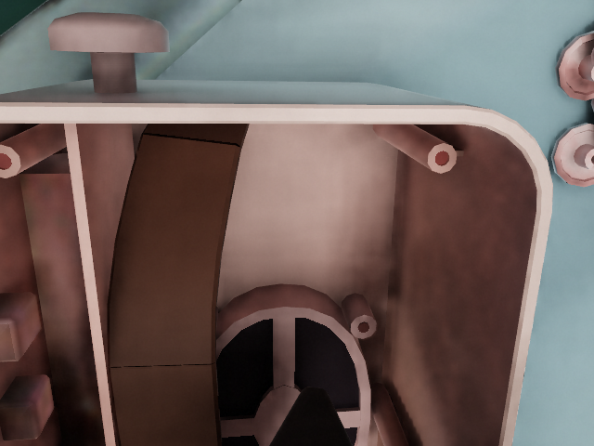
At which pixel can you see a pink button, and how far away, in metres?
(591,156), 0.126 metres

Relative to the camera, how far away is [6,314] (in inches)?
3.41

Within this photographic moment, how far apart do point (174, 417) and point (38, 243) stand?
42 mm

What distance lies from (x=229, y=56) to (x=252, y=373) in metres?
0.07

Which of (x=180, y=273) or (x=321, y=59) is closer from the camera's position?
(x=180, y=273)

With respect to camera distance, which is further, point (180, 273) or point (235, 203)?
point (235, 203)

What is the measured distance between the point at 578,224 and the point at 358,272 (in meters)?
0.06

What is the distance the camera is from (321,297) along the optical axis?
13.3 centimetres

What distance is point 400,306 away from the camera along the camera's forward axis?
134 millimetres

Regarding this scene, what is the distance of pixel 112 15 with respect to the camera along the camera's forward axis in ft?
0.23

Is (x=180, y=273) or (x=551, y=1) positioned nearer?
(x=180, y=273)

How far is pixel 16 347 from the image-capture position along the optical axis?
0.09 meters

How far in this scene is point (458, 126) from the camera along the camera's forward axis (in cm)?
8.7

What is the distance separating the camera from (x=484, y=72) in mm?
126

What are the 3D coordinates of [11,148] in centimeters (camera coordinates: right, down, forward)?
(-4.2, -1.1, 8.1)

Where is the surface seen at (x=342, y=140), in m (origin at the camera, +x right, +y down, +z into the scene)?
(0.011, -0.019, 0.124)

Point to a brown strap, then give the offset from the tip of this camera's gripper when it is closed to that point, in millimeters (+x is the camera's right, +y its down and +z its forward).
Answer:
(174, 210), offset (-25, -41, -15)

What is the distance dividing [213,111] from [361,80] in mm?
68

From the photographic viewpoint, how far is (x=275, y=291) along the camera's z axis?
0.13m
